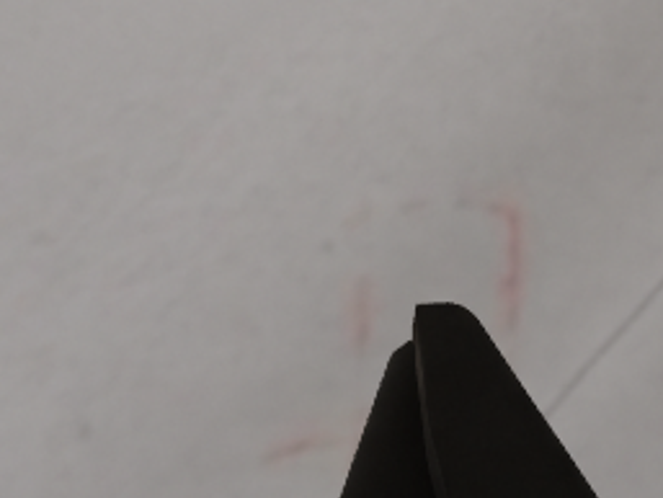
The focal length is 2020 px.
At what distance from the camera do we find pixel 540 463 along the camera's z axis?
0.094 m

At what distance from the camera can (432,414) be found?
0.099m

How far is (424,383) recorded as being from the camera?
10.4 centimetres

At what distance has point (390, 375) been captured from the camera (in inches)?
4.40

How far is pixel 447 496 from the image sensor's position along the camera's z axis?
91 mm
